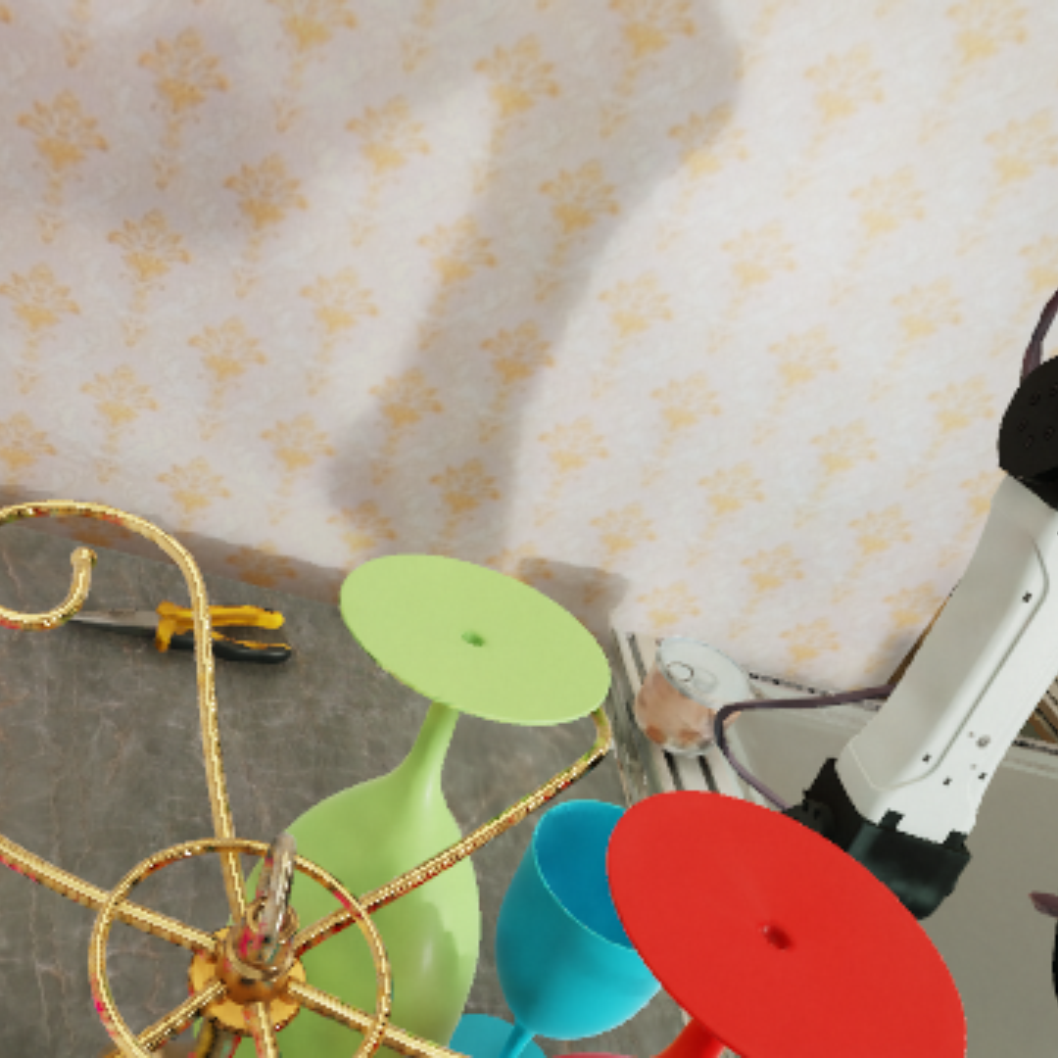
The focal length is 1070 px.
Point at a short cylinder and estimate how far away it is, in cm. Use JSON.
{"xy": [677, 686], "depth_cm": 80.6}
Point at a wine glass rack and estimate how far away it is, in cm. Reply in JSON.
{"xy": [233, 968], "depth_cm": 19.3}
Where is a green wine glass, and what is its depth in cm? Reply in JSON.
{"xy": [498, 668], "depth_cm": 27.7}
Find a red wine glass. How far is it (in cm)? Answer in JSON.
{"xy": [818, 944], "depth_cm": 21.9}
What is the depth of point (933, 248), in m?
0.79
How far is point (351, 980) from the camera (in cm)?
29.8
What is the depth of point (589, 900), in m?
0.53
